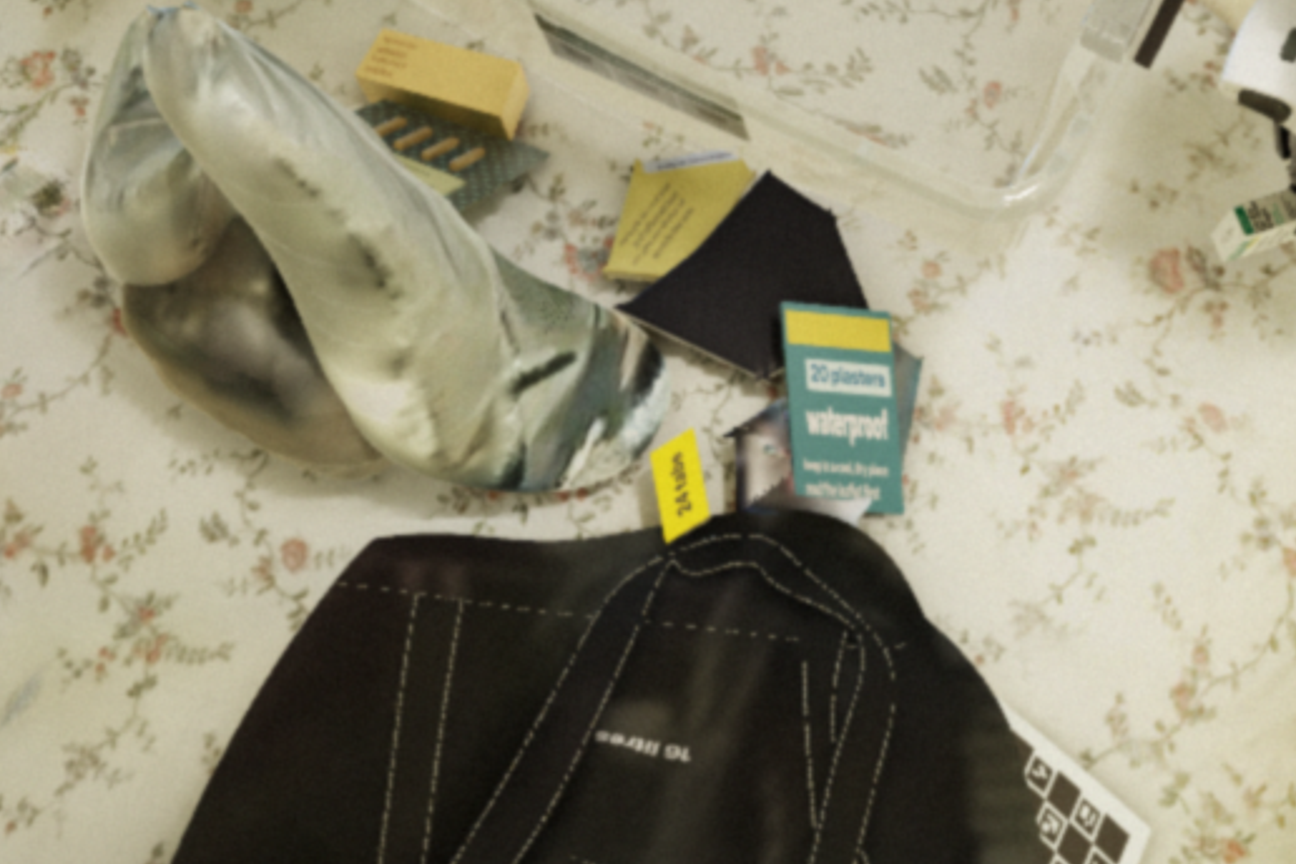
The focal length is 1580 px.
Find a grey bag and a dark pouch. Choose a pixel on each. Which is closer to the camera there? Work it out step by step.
Grey bag: pixel (212, 144), depth ≈ 83.6 cm
Dark pouch: pixel (744, 262), depth ≈ 110.8 cm
Compare the depths: 83.6 < 110.8
Answer: grey bag
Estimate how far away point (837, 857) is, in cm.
87.0
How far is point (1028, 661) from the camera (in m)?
1.044
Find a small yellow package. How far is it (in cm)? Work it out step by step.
Position in the image: (493, 106)
Edges: (364, 60), (524, 104)
Apparent size = √((524 - 364)² + (104 - 60)²) = 166 px
Actual size ≈ 11.9 cm
Distance = focal length · actual size / apparent size = 1580 · 11.9 / 166 = 113.3 cm
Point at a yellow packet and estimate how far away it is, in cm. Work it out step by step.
Position in the image: (686, 199)
Edges: (603, 275), (714, 150)
Apparent size = √((714 - 603)² + (275 - 150)²) = 167 px
Actual size ≈ 12.3 cm
Distance = focal length · actual size / apparent size = 1580 · 12.3 / 167 = 116.4 cm
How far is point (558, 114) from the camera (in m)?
1.193
